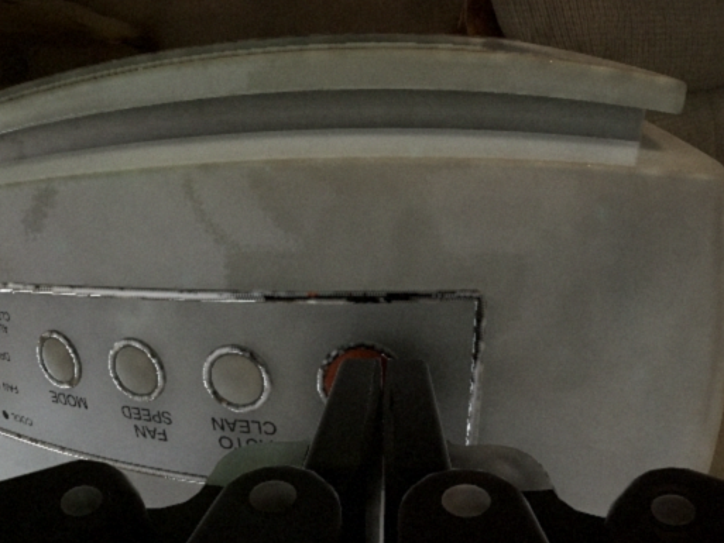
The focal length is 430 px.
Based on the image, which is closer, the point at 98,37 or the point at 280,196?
the point at 280,196

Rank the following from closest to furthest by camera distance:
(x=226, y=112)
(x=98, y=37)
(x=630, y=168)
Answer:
(x=630, y=168) → (x=226, y=112) → (x=98, y=37)

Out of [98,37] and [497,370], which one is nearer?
[497,370]

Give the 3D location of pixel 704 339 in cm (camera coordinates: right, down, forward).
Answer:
(8.4, 1.8, 8.1)

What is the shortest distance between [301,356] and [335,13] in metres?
0.847

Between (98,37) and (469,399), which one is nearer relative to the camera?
(469,399)

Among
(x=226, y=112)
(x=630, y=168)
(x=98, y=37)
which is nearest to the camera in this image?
(x=630, y=168)

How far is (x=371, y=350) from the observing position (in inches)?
3.28

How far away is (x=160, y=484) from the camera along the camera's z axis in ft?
0.311

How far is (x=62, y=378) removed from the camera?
3.52 inches

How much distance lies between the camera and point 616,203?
77 mm

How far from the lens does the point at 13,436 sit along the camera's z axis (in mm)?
95

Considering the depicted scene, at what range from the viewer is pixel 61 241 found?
8.4cm

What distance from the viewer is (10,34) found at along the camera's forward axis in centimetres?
37.6

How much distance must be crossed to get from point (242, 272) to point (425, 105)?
0.056 meters

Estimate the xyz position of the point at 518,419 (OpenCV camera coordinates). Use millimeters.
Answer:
(34, 33, 86)

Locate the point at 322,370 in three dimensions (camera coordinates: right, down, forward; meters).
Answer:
(-0.008, 0.020, 0.085)

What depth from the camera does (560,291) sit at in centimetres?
8.1

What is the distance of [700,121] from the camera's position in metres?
0.404

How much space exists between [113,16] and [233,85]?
1014 mm

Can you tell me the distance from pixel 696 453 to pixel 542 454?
52 mm

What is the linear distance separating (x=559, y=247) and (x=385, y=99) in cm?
5.1

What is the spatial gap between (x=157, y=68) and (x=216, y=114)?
1.9cm
